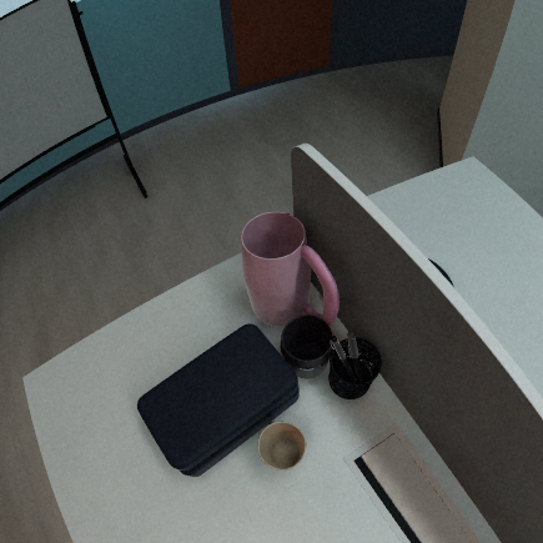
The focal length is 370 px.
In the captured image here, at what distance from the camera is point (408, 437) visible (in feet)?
1.916

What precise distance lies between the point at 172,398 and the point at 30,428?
134.6 cm

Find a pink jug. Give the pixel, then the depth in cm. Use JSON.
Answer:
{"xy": [271, 287], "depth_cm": 61.9}

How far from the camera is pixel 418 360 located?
47.9 centimetres

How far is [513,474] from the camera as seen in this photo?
345 mm

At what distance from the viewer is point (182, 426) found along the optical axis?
1.808 ft

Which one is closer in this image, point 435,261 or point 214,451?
point 214,451

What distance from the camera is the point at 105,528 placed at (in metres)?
0.523

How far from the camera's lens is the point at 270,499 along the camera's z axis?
0.544m

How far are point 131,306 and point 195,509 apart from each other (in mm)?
1299

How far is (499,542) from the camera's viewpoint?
0.439 m

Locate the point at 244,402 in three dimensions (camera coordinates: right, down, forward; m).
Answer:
(-0.047, 0.209, 0.567)

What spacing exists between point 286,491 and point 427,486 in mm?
253

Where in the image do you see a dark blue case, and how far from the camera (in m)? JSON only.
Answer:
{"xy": [234, 367], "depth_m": 0.605}

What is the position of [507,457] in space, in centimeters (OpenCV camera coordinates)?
(29.2, 22.4, 34.9)

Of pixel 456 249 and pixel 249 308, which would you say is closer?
pixel 249 308

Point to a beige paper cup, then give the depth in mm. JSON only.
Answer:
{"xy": [288, 442], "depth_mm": 595}

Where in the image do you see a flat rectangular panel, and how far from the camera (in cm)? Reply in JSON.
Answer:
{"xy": [391, 469], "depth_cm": 55.2}

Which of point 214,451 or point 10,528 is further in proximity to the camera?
point 10,528

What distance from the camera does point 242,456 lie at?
0.594 m

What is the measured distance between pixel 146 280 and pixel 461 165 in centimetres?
147.1
